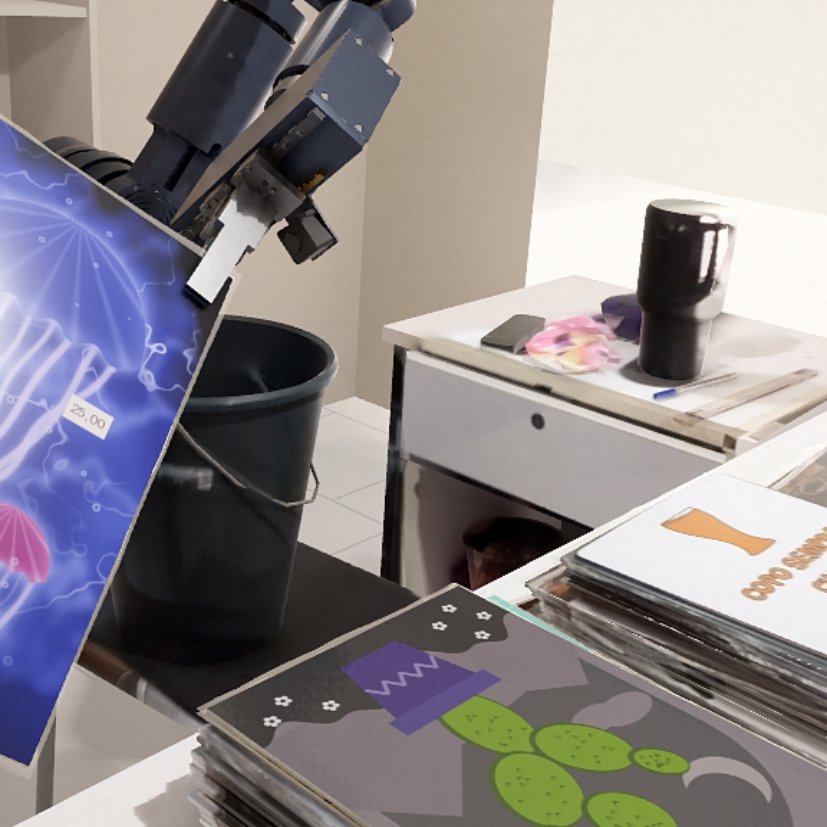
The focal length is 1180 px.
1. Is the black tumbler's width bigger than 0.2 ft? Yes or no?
yes
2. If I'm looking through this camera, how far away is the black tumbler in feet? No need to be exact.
5 ft
